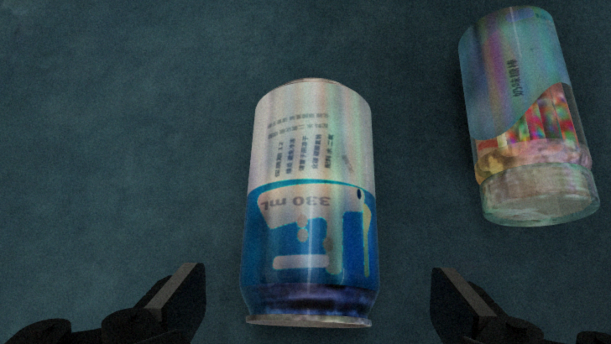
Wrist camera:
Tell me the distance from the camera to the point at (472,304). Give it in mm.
112
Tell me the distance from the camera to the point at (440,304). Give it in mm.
133
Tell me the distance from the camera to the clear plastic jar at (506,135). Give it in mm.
195
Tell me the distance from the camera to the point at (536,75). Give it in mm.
200
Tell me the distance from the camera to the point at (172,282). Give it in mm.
124
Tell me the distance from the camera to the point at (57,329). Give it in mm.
95
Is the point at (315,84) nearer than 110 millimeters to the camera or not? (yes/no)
no
